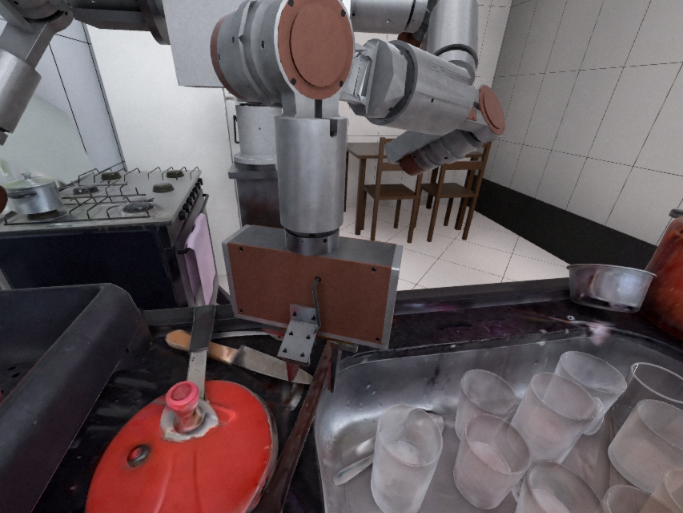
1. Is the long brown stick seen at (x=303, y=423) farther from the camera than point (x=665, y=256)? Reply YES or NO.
NO.
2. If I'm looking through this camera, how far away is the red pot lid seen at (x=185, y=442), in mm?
284 mm.
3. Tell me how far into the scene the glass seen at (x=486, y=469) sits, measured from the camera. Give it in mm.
344 mm.
